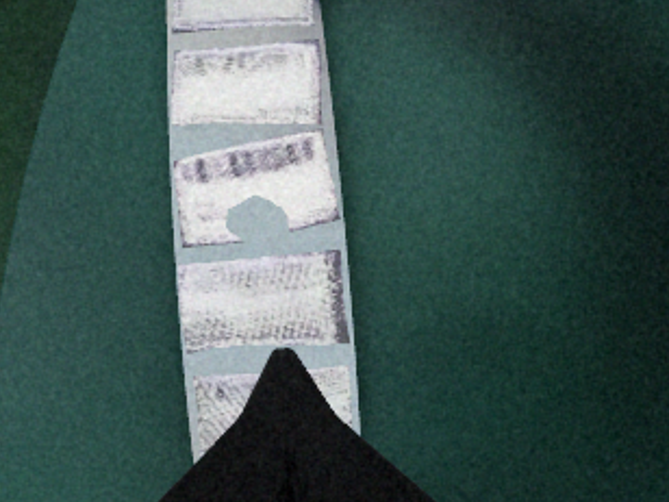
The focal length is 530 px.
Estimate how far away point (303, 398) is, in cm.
8.6
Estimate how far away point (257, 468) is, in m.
0.064
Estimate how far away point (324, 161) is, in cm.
18.7
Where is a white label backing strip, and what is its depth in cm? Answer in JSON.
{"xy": [270, 237], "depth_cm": 19.0}
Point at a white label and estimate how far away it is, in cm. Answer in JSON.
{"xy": [268, 296], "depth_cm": 18.7}
